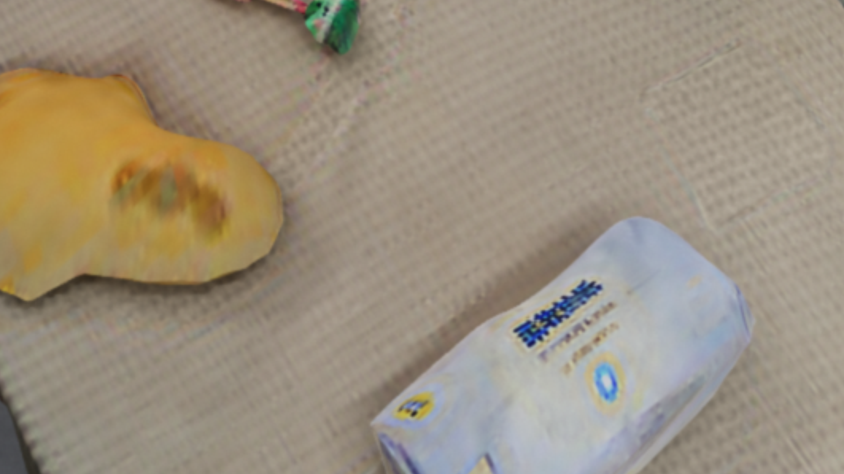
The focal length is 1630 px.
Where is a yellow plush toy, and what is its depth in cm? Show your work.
Location: (53, 183)
Endpoints: (81, 76), (99, 274)
Apparent size = sqrt((99 - 81)^2 + (274 - 76)^2) = 199 px
Physical size ≈ 13.0 cm
Distance = focal length * physical size / apparent size = 1630 * 13.0 / 199 = 106.5 cm
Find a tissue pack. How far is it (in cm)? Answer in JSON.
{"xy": [560, 444], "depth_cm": 88.4}
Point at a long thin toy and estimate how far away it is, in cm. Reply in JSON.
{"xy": [337, 26], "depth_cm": 104.9}
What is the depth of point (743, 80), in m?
1.08
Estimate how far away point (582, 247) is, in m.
1.03
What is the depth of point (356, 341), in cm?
100.1
